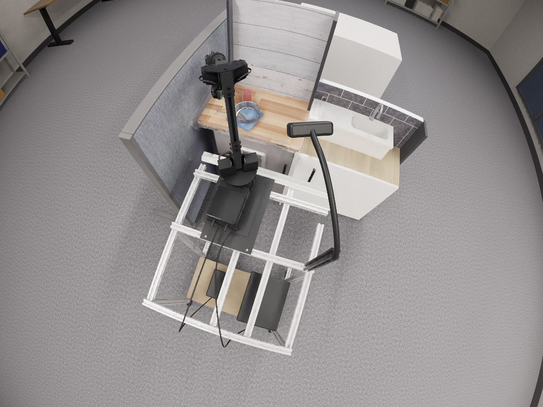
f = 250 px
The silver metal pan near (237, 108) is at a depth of 89 centimeters.
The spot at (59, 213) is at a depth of 127 centimeters.
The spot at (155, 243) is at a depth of 128 centimeters.
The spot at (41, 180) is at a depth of 134 centimeters.
